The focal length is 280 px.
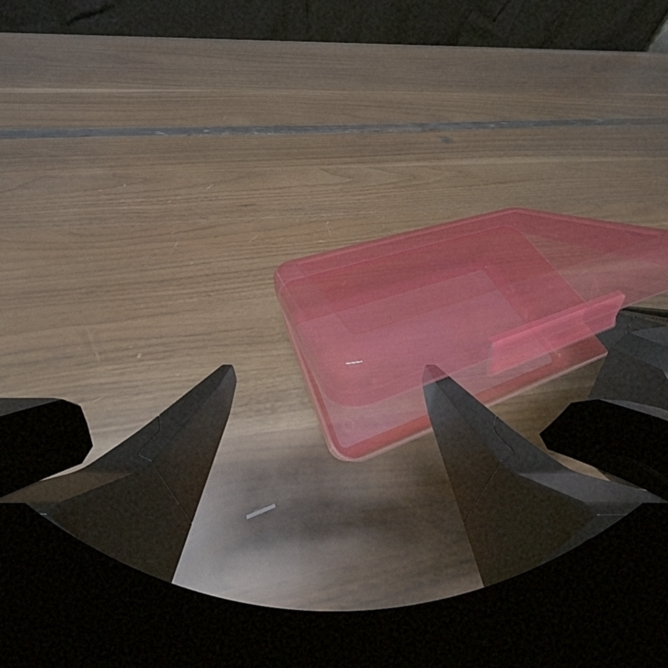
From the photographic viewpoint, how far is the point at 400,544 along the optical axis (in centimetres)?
16.5

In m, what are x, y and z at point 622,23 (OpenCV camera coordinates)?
(0.616, -0.664, 0.606)

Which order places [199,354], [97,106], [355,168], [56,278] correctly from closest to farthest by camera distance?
[199,354]
[56,278]
[355,168]
[97,106]

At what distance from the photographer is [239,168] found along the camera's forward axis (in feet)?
1.026

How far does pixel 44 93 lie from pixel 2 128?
81 millimetres

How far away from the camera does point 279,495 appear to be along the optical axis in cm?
17.2

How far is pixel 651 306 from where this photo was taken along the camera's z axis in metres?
0.262

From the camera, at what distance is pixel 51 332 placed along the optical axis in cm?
21.0

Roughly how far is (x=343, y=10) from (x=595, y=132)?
0.483 metres

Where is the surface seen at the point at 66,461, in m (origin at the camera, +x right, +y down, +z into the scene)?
(-0.012, 0.006, 0.013)

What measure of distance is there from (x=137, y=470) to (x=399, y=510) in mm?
154

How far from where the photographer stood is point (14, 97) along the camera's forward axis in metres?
0.346

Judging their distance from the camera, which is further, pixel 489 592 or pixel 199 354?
pixel 199 354

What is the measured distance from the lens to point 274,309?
0.762 ft

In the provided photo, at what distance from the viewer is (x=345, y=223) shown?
285 millimetres

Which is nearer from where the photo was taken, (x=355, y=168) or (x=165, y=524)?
(x=165, y=524)

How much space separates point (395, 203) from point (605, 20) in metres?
0.782

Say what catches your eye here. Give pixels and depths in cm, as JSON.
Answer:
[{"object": "translucent pink container", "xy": [411, 328], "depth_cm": 10.2}]
